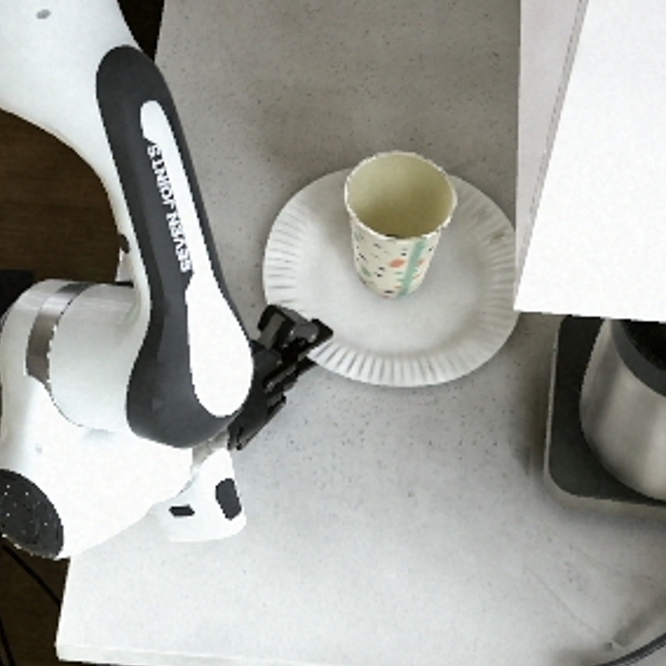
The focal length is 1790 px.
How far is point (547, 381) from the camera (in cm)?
147.9
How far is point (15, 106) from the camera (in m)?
1.11
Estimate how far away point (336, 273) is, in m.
1.52
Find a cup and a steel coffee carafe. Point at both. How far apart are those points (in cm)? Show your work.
Cup: at (402, 235), depth ~ 153.8 cm
Steel coffee carafe: at (660, 430), depth ~ 130.5 cm
Gap across the image ~ 23.3 cm
Depth gap = 153.8 - 130.5 = 23.3 cm
Total distance = sqrt(gap across the image**2 + depth gap**2) = sqrt(23.3**2 + 23.3**2) = 33.0 cm
